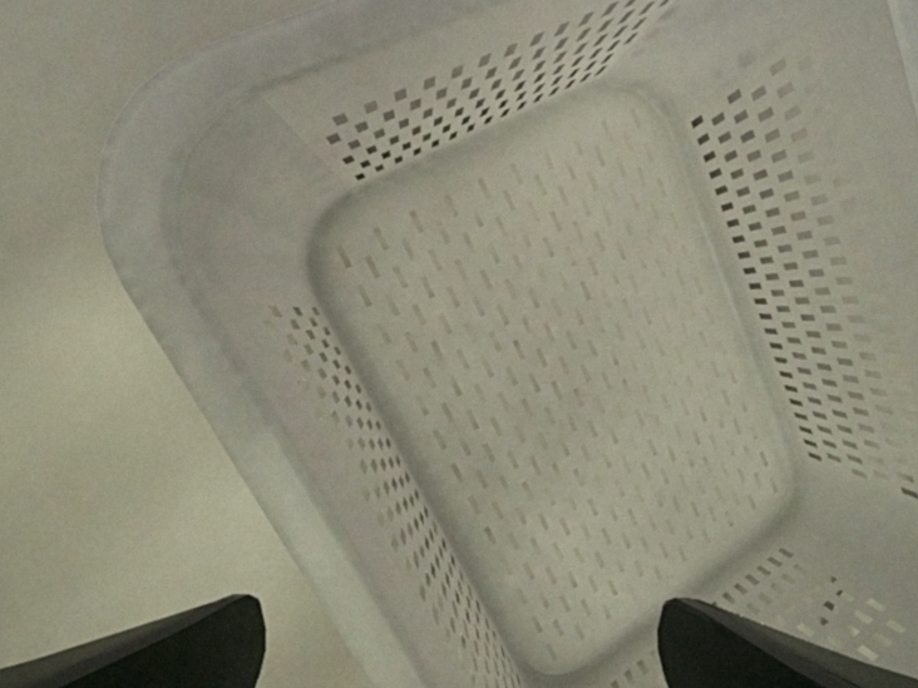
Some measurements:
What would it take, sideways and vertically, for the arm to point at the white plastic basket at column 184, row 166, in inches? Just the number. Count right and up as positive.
[-2.7, +2.1]
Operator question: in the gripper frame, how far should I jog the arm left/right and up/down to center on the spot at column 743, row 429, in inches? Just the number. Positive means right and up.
[+5.8, -4.8]
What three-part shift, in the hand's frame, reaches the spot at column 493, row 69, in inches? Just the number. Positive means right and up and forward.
[+0.1, +2.9, +8.6]
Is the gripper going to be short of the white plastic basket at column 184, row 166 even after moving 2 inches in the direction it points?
yes
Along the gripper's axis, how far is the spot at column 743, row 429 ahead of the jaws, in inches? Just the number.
8.2
